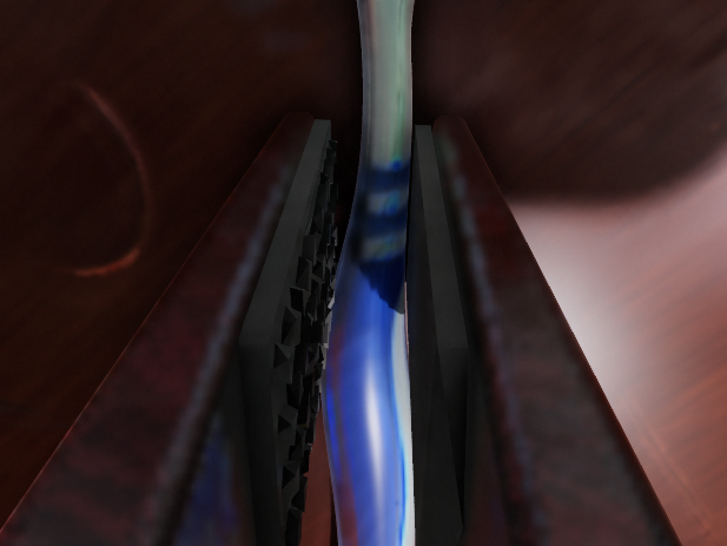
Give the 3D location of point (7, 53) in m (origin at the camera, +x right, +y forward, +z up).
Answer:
(-0.048, 0.088, 0.030)

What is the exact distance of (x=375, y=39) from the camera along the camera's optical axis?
3.17 inches

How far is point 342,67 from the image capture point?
0.287ft

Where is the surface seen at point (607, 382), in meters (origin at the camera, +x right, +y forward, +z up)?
(0.038, 0.100, -0.017)

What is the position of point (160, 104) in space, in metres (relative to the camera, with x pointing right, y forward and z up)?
(-0.028, 0.090, 0.023)

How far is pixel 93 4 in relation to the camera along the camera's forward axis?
0.283ft

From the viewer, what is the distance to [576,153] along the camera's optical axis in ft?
0.29

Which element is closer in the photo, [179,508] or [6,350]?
[179,508]

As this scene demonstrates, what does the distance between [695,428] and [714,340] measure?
0.01 m

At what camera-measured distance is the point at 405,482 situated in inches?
3.66

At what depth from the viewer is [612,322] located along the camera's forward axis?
0.10m

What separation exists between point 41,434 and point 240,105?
0.06 meters

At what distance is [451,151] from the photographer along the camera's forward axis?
7.2 centimetres

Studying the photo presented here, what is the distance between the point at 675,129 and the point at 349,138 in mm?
45

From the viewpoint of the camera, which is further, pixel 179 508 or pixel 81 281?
pixel 81 281

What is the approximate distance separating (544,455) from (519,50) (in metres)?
0.07

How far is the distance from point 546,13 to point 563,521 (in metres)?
0.07

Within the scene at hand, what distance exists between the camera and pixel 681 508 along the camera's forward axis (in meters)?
0.11

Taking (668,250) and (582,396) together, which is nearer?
(582,396)

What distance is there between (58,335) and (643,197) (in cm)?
9.0

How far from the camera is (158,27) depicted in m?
0.09
